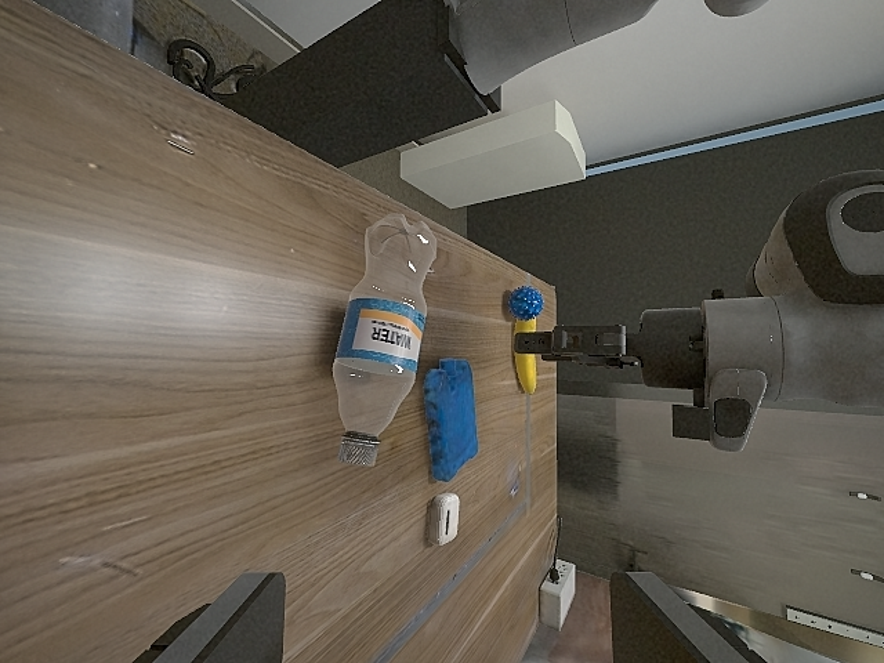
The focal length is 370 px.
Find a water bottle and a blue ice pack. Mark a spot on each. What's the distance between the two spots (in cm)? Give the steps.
Water bottle: at (395, 272), depth ~ 31.3 cm
Blue ice pack: at (457, 439), depth ~ 45.9 cm
Offset across the image ~ 19.2 cm
Depth offset = 45.9 - 31.3 = 14.6 cm
Straight-line distance = sqrt(offset across the image**2 + depth offset**2) = sqrt(19.2**2 + 14.6**2) = 24.1 cm
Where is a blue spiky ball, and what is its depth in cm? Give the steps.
Pixel: (526, 297)
Edges: (516, 317), (535, 288)
Size in pixels = sqrt((535 - 516)**2 + (317 - 288)**2) = 35 px
True size ~ 5.9 cm
Depth = focal length * true size / size in pixels = 370 * 5.9 / 35 = 62.4 cm
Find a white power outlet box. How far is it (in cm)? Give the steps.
Pixel: (553, 608)
Edges: (543, 625), (568, 562)
Size in pixels = sqrt((568 - 543)**2 + (625 - 562)**2) = 68 px
True size ~ 15.1 cm
Depth = focal length * true size / size in pixels = 370 * 15.1 / 68 = 82.2 cm
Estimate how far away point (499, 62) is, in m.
0.520
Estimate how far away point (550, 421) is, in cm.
88.7
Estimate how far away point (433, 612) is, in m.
0.446
